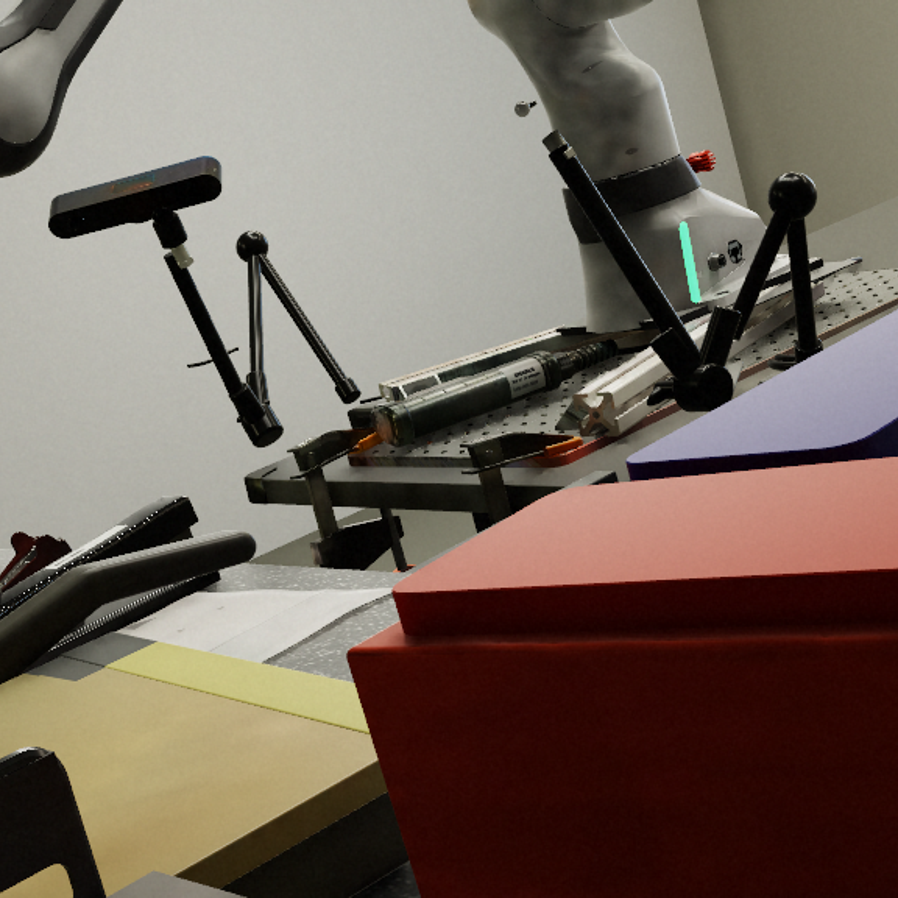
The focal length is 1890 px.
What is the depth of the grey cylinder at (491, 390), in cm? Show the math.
Physical size ~ 25.4 cm
Edges: (376, 430), (618, 348)
Apparent size = sqrt((618 - 376)**2 + (430 - 348)**2) = 256 px
Depth = focal length * physical size / apparent size = 1890 * 25.4 / 256 = 187.5 cm
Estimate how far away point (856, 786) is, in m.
0.364
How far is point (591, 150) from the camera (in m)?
1.743
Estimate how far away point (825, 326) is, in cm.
175.2
